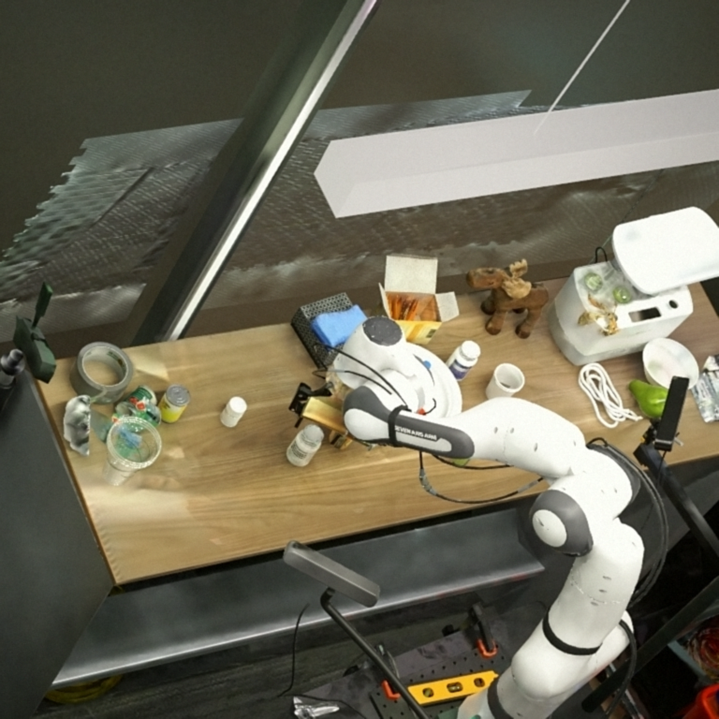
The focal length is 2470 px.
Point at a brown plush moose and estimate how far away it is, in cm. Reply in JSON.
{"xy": [524, 298], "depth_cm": 482.5}
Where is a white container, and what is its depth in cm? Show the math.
Location: (662, 268)
Edges: (566, 357), (708, 215)
Size in the image = √((708 - 566)² + (357 - 215)²) = 201 px
Real size ≈ 39.5 cm
Distance = focal length · real size / size in the image = 2470 · 39.5 / 201 = 485.4 cm
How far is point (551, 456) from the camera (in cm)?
403.2
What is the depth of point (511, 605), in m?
5.804
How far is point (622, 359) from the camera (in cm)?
498.4
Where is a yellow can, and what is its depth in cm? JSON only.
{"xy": [169, 415], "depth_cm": 446.5}
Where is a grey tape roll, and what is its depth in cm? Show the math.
Location: (80, 377)
Edges: (75, 358), (126, 387)
Size in the image = √((126 - 75)² + (387 - 358)²) = 59 px
Real size ≈ 10.4 cm
Distance = focal length · real size / size in the image = 2470 · 10.4 / 59 = 435.4 cm
